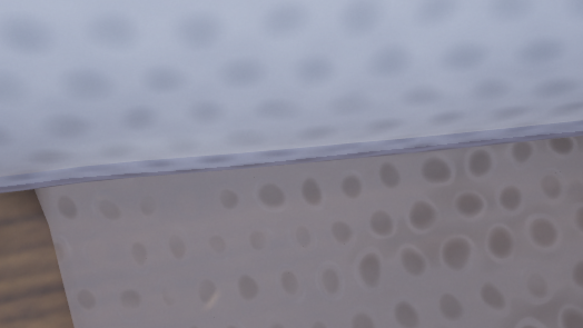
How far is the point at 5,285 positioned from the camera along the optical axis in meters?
0.166

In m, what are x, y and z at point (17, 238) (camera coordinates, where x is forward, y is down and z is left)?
(0.170, 0.016, 0.060)

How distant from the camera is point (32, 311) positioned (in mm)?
163

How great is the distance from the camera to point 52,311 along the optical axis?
0.163 metres

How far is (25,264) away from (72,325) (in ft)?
0.059

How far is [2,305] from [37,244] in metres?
0.015

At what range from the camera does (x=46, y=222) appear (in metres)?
0.172

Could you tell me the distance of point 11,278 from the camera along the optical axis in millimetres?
166

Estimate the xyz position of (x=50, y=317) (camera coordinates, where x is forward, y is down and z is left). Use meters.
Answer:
(0.163, 0.032, 0.051)

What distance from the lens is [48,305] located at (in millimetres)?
164

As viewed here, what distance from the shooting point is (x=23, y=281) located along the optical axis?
0.166 m

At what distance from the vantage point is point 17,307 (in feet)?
0.537

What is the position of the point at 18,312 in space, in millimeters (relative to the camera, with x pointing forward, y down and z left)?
(163, 31, 57)

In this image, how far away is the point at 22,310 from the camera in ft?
0.536
